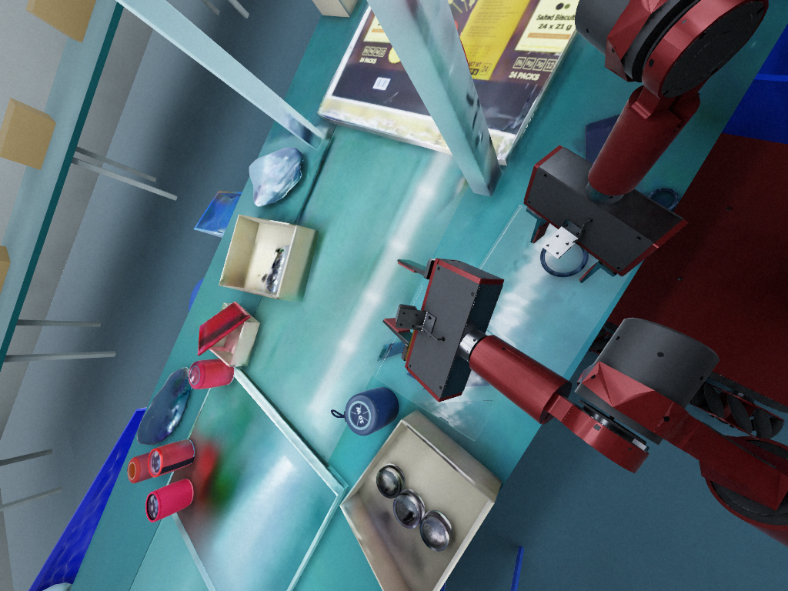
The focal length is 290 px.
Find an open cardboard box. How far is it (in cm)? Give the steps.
Position in the image: (275, 258)
Endpoints: (260, 295), (277, 221)
Apparent size = sqrt((277 - 260)^2 + (295 - 221)^2) = 76 px
Physical size: about 21.2 cm
Depth = focal length * physical size / apparent size = 290 * 21.2 / 76 = 80.9 cm
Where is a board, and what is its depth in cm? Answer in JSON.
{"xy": [244, 514], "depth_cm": 74.1}
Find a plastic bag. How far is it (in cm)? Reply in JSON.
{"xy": [268, 189], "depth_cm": 81.1}
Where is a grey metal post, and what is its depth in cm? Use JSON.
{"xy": [433, 60], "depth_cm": 28.3}
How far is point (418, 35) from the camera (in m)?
0.258
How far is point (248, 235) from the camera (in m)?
0.850
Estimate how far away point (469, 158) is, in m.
0.443
